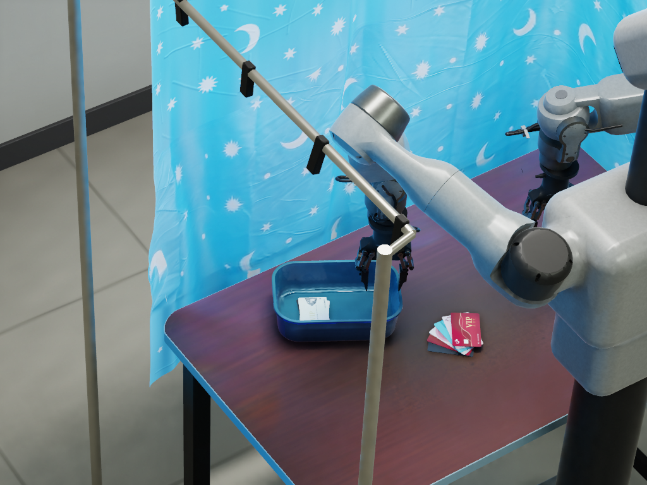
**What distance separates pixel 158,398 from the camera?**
4.96 m

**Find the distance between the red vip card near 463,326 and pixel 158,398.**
1.08 m

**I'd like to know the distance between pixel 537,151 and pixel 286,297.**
0.68 m

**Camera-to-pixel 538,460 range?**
4.88 m

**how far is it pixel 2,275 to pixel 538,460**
1.35 m

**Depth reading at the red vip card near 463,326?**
4.11 m

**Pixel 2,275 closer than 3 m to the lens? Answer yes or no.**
no

